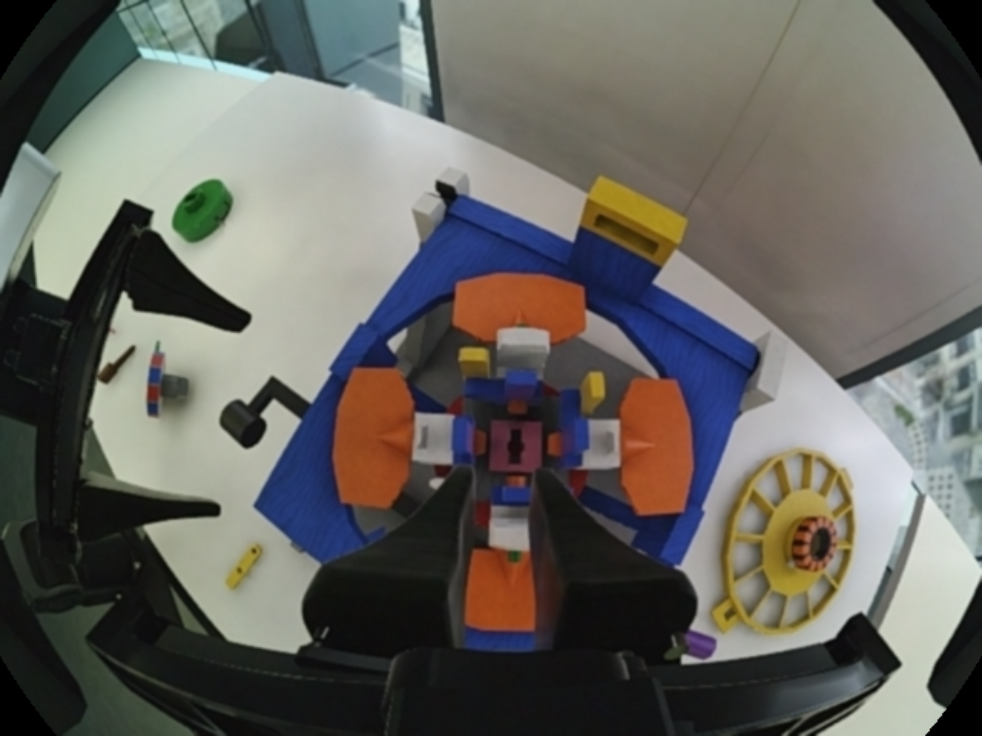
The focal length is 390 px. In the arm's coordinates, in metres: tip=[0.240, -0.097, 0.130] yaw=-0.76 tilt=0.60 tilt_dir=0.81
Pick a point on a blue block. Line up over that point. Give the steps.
Blue block: at (576, 437)
Going straight down, the gripper lands at: (498, 490)
Error right in the image ≈ 0.033 m
Error up in the image ≈ 0.023 m
Image right, in the arm's axes = (cos(yaw), sin(yaw)) = (cos(-0.76), sin(-0.76)) = (0.725, -0.689)
Image up, in the arm's axes = (-sin(yaw), cos(yaw)) = (0.689, 0.725)
Move = error right * image right + error up * image up = 0.033 * (0.725, -0.689) + 0.023 * (0.689, 0.725) = (0.040, -0.006) m
New position = tip + move = (0.240, -0.097) + (0.040, -0.006) = (0.280, -0.103) m
Length of the move = sqrt(0.040^2 + (-0.006)^2) = 0.040 m
Lined up to begin with (within 0.02 m)? 0.040 >= 0.02, so no
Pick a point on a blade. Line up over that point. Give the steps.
Blade: at (367, 407)
Going straight down, the gripper lands at: (498, 490)
Error right in the image ≈ -0.073 m
Error up in the image ≈ 0.040 m
Image right, in the arm's axes = (cos(yaw), sin(yaw)) = (cos(-0.76), sin(-0.76)) = (0.725, -0.689)
Image up, in the arm's axes = (-sin(yaw), cos(yaw)) = (0.689, 0.725)
Move = error right * image right + error up * image up = -0.073 * (0.725, -0.689) + 0.040 * (0.689, 0.725) = (-0.025, 0.079) m
New position = tip + move = (0.240, -0.097) + (-0.025, 0.079) = (0.215, -0.018) m
Length of the move = sqrt((-0.025)^2 + 0.079^2) = 0.083 m
Lined up to begin with (within 0.02 m)? 0.083 >= 0.02, so no
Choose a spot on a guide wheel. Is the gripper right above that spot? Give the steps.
Guide wheel: at (797, 569)
Going straight down, the gripper lands at: (498, 490)
Error right in the image ≈ 0.345 m
Error up in the image ≈ -0.111 m
Image right, in the arm's axes = (cos(yaw), sin(yaw)) = (cos(-0.76), sin(-0.76)) = (0.725, -0.689)
Image up, in the arm's axes = (-sin(yaw), cos(yaw)) = (0.689, 0.725)
Move = error right * image right + error up * image up = 0.345 * (0.725, -0.689) + (-0.111) * (0.689, 0.725) = (0.174, -0.318) m
New position = tip + move = (0.240, -0.097) + (0.174, -0.318) = (0.414, -0.415) m
Length of the move = sqrt(0.174^2 + (-0.318)^2) = 0.362 m
Lined up (within 0.02 m)? 0.362 >= 0.02, so no
